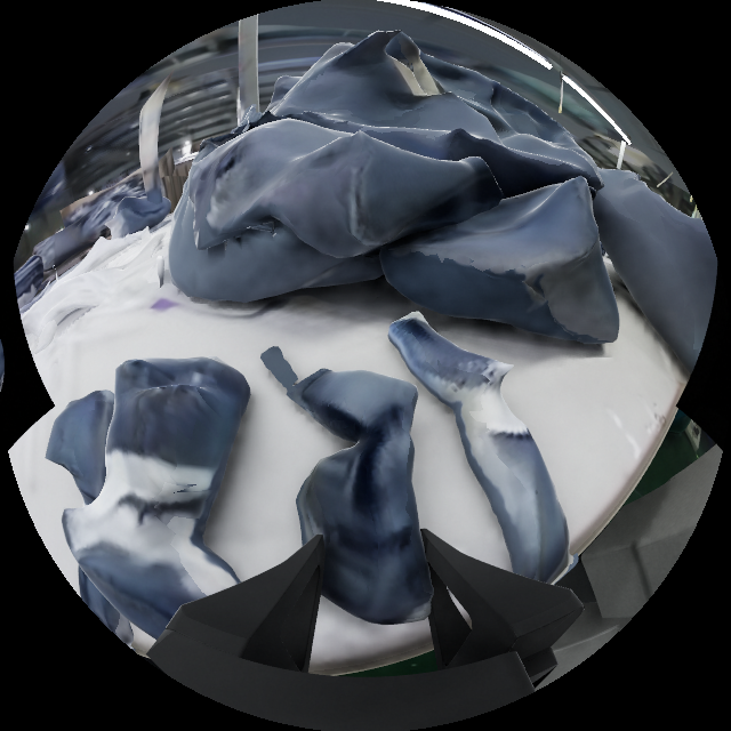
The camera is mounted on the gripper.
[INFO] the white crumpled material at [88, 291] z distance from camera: 11.8 in
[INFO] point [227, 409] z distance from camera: 4.8 in
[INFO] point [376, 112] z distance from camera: 10.6 in
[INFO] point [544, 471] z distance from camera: 4.0 in
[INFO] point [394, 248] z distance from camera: 7.9 in
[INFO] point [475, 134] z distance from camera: 9.3 in
